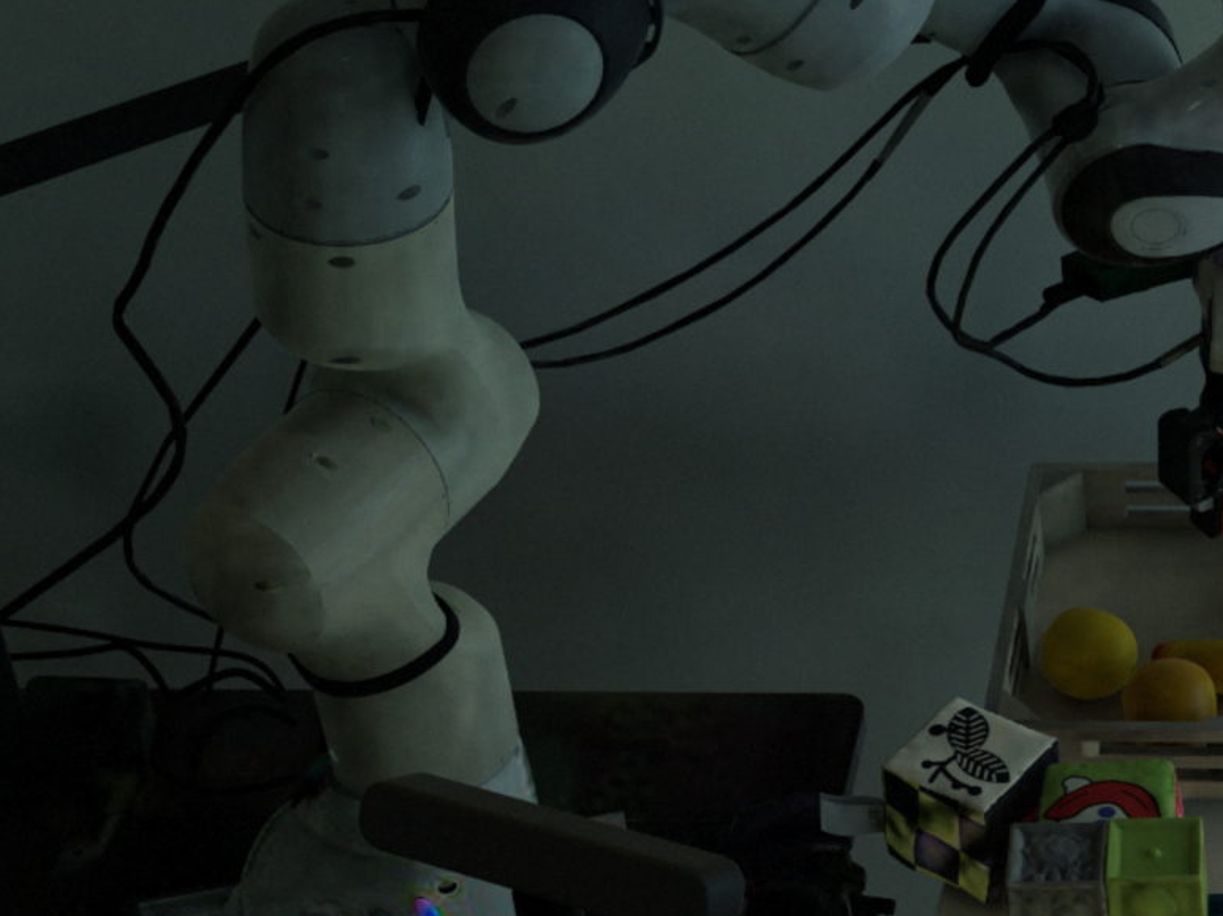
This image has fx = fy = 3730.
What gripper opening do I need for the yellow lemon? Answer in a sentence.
The yellow lemon has a width of 0.06 meters.
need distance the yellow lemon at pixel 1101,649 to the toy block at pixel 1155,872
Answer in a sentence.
The yellow lemon at pixel 1101,649 and the toy block at pixel 1155,872 sit about 0.29 meters from each other.
